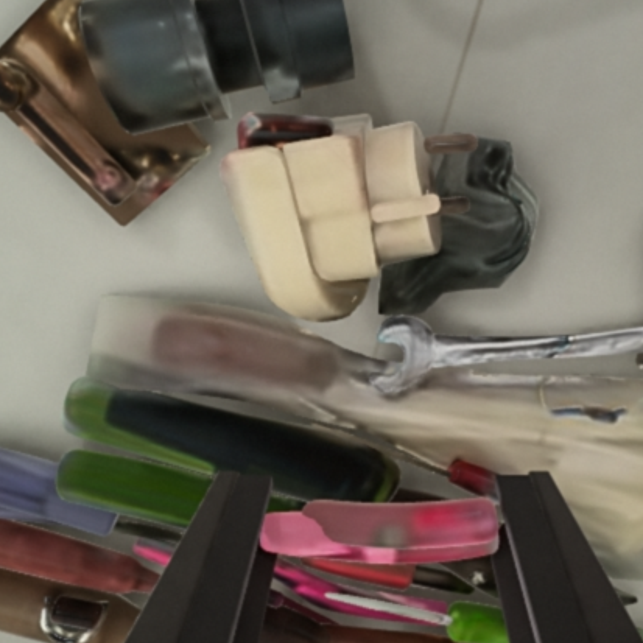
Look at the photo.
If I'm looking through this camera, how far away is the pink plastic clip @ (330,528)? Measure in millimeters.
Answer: about 134 mm
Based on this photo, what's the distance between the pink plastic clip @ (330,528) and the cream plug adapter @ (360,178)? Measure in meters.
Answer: about 0.084 m
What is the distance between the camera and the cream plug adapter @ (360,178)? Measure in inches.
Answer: about 6.3 in
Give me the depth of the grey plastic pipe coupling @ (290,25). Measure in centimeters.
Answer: about 15.4 cm
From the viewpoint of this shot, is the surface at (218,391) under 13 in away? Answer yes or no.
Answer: yes
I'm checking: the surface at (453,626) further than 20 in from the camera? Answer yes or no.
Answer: no
